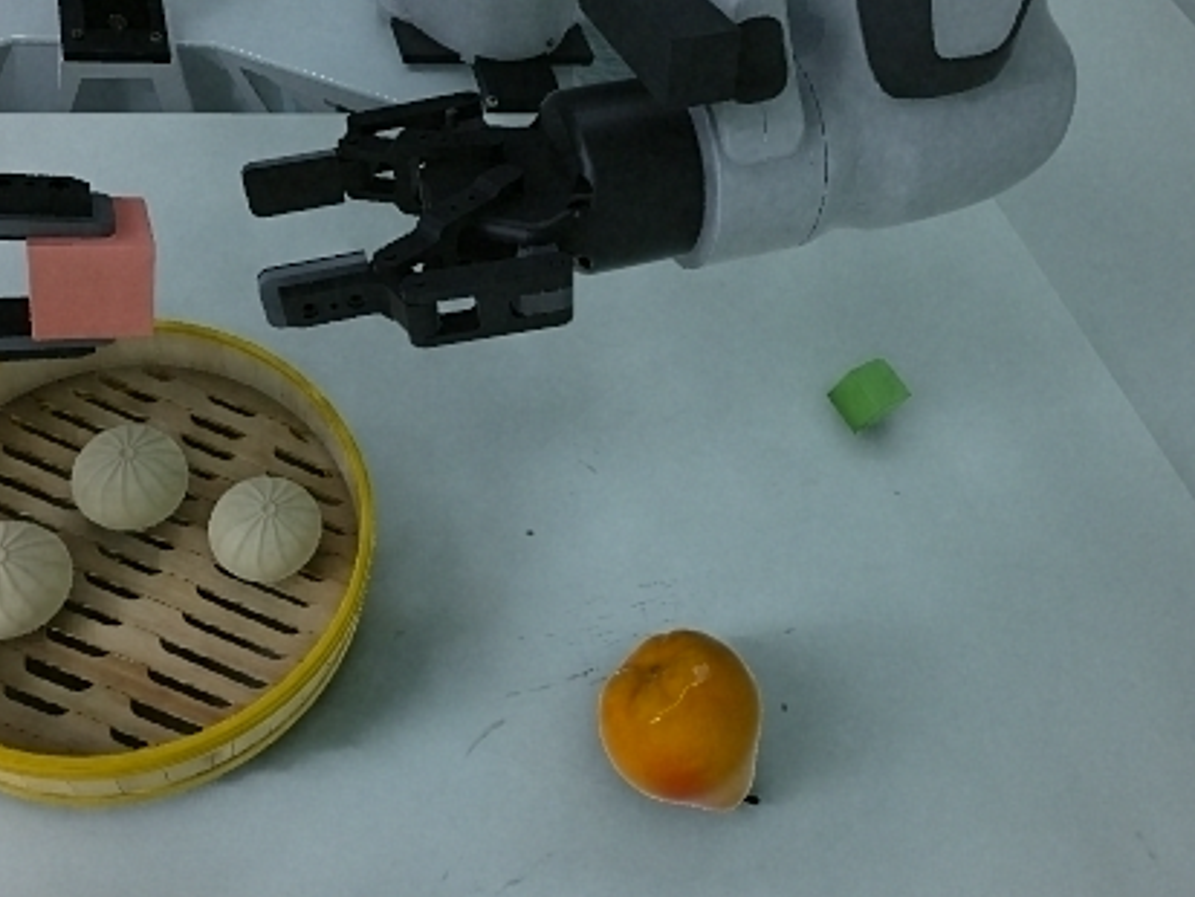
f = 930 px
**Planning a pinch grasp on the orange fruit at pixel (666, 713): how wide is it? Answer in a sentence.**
It measures about 79 mm.

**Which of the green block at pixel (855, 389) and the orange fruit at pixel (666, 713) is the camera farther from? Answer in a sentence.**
The green block is further away.

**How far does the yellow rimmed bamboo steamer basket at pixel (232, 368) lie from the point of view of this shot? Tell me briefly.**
Approximately 506 mm.

